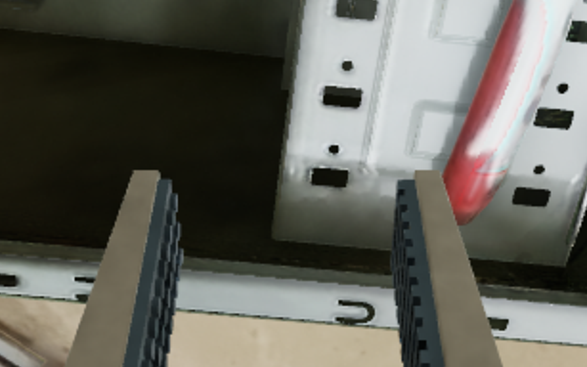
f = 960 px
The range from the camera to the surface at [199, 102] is 360 millimetres.
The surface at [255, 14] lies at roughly 391 millimetres from the camera.
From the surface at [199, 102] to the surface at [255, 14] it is 53 millimetres.
